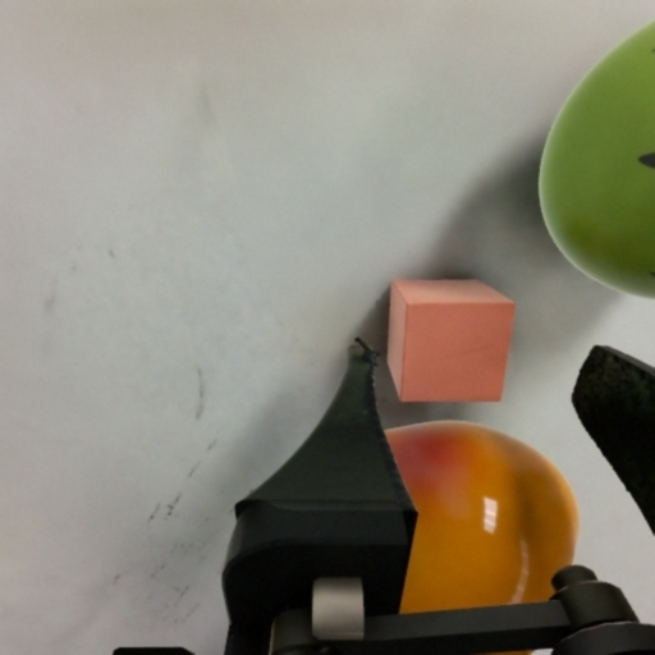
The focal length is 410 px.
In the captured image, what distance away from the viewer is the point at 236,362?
0.558 feet

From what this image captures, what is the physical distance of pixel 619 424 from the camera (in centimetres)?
10.6

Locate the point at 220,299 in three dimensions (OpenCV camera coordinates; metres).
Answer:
(-0.042, -0.011, 0.161)

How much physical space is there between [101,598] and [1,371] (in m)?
0.13

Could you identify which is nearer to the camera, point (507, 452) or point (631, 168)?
point (631, 168)

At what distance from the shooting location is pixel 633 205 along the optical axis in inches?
3.67

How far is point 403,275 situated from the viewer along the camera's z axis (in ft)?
0.52

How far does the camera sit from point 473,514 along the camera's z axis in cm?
11.5

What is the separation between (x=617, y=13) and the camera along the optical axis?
13.2 centimetres

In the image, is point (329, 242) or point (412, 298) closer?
point (412, 298)

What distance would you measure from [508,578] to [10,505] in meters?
0.22

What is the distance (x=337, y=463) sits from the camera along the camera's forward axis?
64 millimetres

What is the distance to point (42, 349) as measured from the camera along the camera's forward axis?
0.17 meters

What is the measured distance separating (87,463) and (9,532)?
60 mm

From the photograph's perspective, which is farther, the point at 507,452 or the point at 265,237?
the point at 265,237

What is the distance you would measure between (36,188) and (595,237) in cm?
18.2

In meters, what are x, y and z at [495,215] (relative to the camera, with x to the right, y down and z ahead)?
(0.063, -0.042, 0.152)
